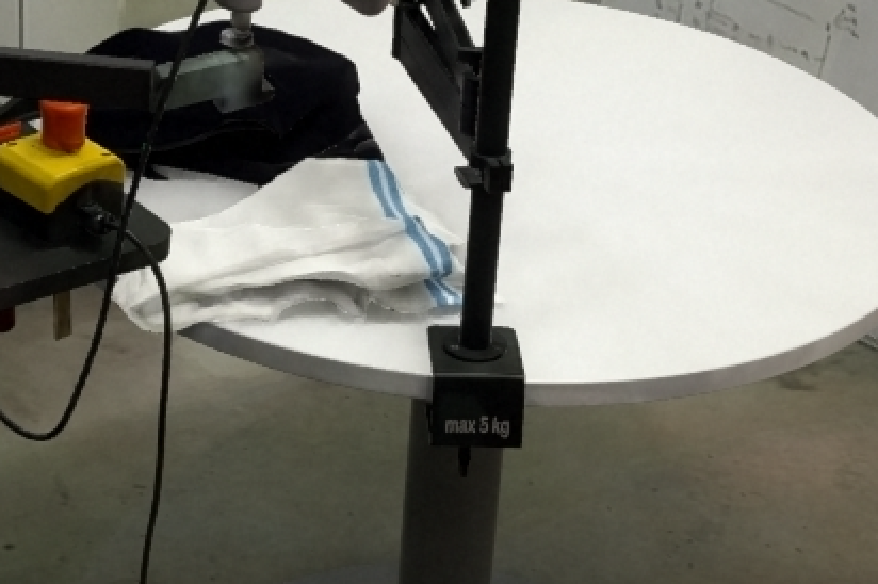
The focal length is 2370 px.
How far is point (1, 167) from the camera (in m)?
1.87
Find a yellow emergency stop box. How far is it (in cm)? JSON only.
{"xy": [58, 192], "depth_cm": 183.7}
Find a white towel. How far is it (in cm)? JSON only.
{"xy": [408, 263], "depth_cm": 205.4}
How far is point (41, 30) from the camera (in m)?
3.35
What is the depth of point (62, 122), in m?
1.84
